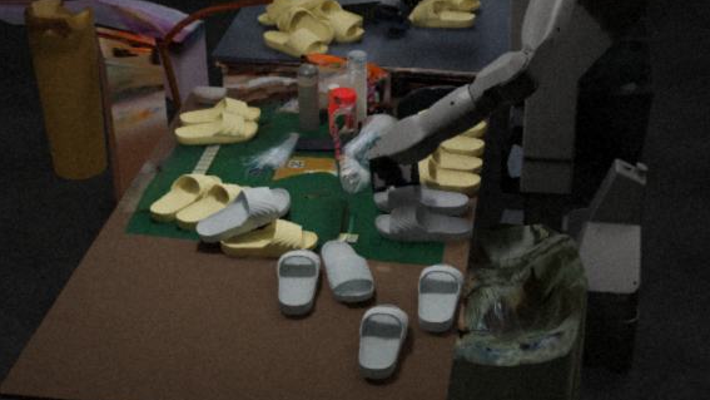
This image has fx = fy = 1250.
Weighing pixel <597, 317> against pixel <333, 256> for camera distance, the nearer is pixel <333, 256>.
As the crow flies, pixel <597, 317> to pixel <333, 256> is 103 cm.
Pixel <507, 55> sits 309 cm from the camera.
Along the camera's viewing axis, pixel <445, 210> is 346 cm out.
